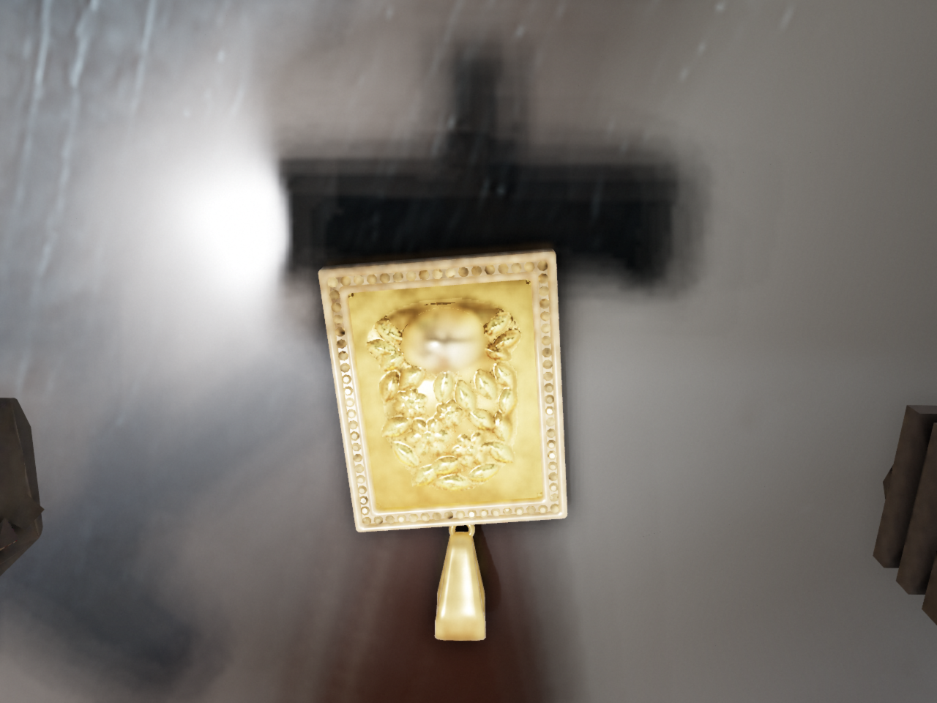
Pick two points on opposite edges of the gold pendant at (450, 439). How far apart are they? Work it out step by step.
Physical size ≈ 6.8 cm
Endpoints: (436, 257), (467, 640)
Apparent size = √((467 - 436)² + (640 - 257)²) = 384 px
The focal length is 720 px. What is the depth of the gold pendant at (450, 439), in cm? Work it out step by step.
Distance = focal length × physical size / apparent size = 720 × 6.8 / 384 = 12.8 cm
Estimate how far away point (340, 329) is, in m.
0.117
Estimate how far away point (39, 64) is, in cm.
10.9
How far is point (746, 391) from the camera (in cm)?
12.4
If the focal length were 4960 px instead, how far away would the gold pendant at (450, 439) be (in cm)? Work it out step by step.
Distance = focal length × physical size / apparent size = 4960 × 6.8 / 384 = 87.8 cm
